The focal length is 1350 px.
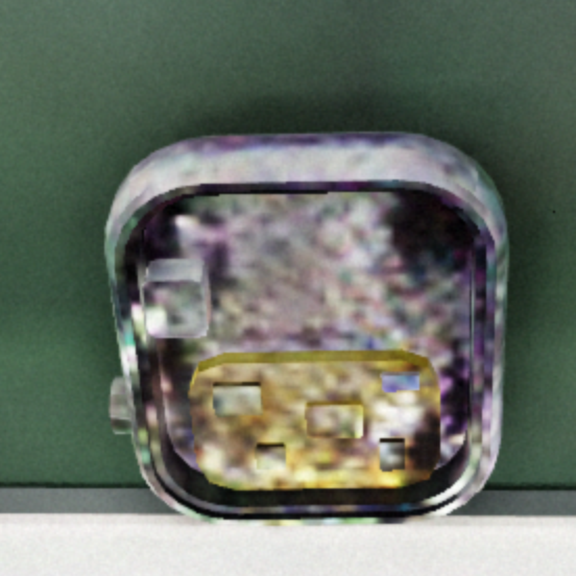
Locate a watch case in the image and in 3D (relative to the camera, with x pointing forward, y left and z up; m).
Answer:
[238,255], at (0.134, 0.005, 0.003)

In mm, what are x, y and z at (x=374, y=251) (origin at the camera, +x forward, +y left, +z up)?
(133, -9, 4)

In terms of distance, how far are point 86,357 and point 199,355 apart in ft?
0.051

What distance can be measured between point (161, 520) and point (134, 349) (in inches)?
1.19

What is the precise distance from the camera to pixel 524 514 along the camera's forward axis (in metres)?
0.156

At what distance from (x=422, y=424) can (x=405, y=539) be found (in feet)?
0.067

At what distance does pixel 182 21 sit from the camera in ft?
0.415

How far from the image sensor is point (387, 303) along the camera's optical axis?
137 millimetres

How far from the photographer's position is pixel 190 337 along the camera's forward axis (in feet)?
0.445

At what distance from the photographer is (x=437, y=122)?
0.431 ft

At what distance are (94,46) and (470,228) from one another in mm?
40

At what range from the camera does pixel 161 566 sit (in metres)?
0.162

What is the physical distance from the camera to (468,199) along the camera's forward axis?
12.4 cm

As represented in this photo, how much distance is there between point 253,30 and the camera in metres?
0.127

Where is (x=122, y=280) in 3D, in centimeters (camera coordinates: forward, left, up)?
(13.1, 1.6, 0.1)
